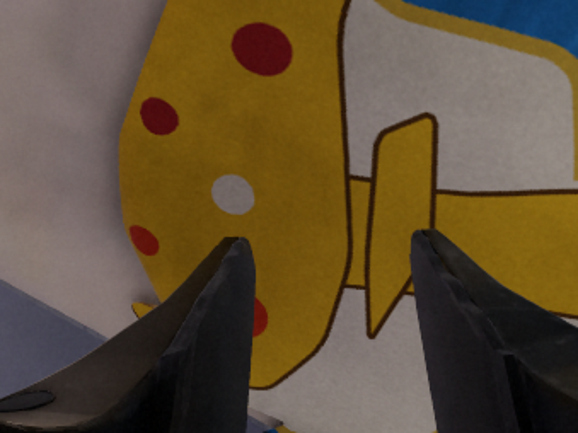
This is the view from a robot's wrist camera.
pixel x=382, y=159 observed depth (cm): 19.3
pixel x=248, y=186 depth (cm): 21.2
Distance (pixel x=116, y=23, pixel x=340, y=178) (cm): 8.0
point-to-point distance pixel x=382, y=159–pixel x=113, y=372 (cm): 12.7
